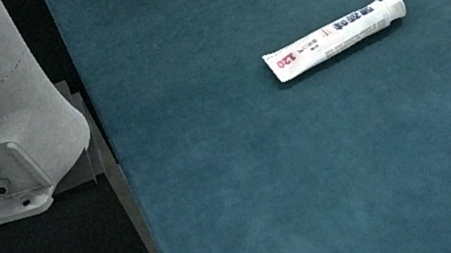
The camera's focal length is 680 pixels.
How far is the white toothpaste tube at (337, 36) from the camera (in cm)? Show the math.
Real size ≈ 15.6 cm
Endpoints: (271, 70), (388, 12)
Size in pixels = √((388 − 271)² + (70 − 12)²) = 131 px
Distance from the camera = focal length × real size / size in pixels = 680 × 15.6 / 131 = 81.0 cm
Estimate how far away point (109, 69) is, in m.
0.849
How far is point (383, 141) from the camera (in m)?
0.715
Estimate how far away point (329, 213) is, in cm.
66.3
